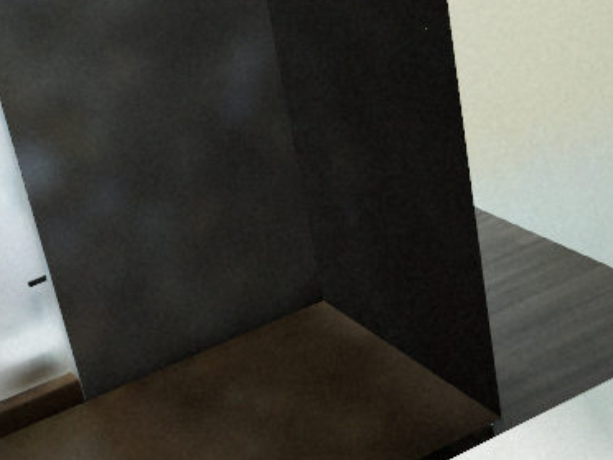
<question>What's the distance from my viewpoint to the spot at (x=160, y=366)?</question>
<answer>About 11.0 feet.</answer>
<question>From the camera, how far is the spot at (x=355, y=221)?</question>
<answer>About 10.5 feet.</answer>
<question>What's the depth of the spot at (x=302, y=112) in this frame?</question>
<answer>About 10.6 feet.</answer>
